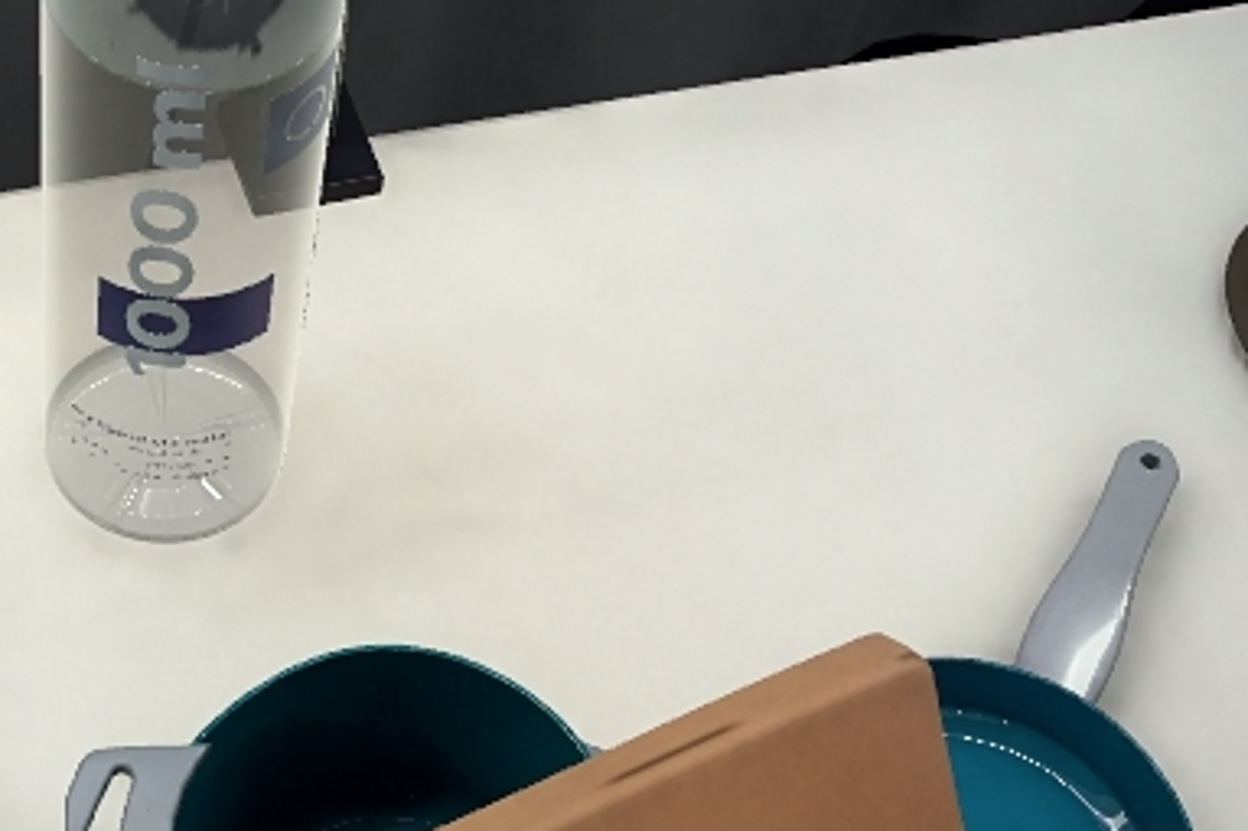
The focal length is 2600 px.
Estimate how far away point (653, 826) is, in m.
0.57
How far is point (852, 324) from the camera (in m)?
0.82
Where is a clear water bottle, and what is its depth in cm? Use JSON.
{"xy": [226, 148], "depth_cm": 61.1}
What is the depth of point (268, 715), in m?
0.65
